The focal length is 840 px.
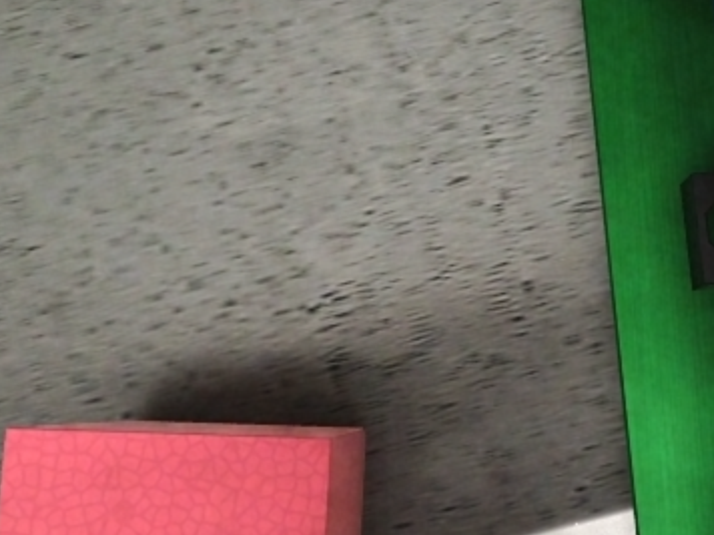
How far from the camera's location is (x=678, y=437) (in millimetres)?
198

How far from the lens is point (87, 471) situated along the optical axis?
157 mm

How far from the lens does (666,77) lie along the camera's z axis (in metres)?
0.213

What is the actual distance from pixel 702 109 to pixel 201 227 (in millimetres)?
135

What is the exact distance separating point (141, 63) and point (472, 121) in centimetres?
9.0

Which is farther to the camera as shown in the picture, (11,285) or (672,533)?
(11,285)

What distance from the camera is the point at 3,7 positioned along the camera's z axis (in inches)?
9.51

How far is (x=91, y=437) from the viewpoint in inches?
6.22

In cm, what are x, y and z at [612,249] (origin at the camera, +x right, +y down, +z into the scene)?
(6.6, -0.5, 20.7)

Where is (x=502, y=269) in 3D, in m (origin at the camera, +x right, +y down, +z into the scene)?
(0.038, 0.001, 0.214)

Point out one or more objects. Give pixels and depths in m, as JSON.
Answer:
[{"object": "black bar", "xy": [704, 271], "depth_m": 0.193}]

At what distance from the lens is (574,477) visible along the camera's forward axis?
8.01 inches

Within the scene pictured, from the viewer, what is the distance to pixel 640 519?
0.196 meters

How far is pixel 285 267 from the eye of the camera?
221 millimetres

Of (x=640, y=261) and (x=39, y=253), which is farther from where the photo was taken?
(x=39, y=253)

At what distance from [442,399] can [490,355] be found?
0.054 ft

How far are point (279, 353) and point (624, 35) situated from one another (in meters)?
0.123
